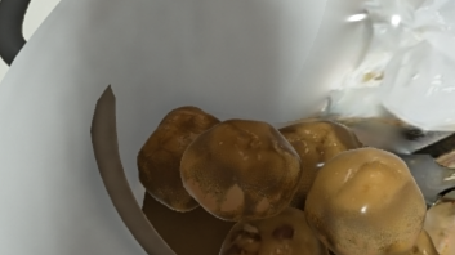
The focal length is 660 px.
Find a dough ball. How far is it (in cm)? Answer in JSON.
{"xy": [369, 198], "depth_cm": 23.3}
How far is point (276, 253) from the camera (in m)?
0.241
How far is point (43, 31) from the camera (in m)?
0.271
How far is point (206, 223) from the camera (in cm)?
29.4
